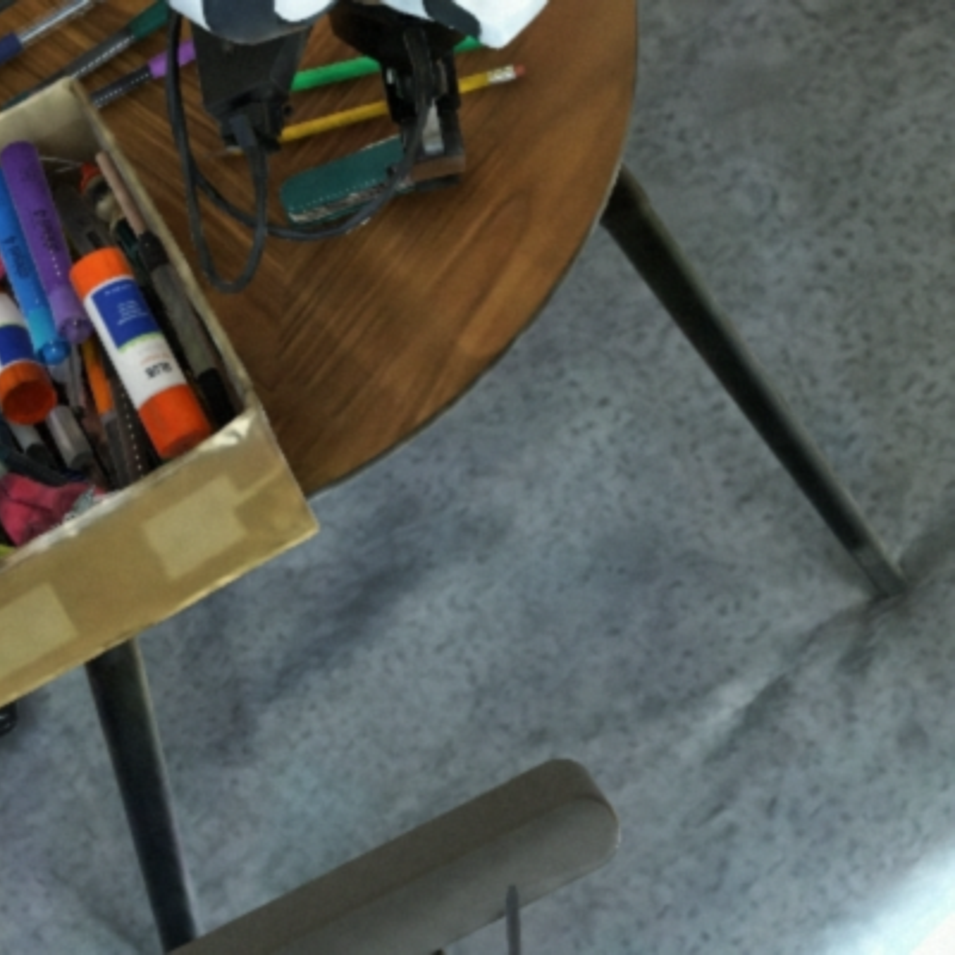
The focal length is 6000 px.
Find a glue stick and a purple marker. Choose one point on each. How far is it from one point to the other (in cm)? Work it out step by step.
Glue stick: at (132, 349), depth ≈ 281.5 cm
Purple marker: at (15, 165), depth ≈ 289.6 cm
Offset across the image ≈ 10.7 cm
Depth offset = 289.6 - 281.5 = 8.1 cm
Total distance = √(offset across the image² + depth offset²) = √(10.7² + 8.1²) = 13.4 cm
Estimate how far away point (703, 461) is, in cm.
338.1
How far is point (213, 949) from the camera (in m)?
2.07
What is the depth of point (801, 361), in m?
3.39
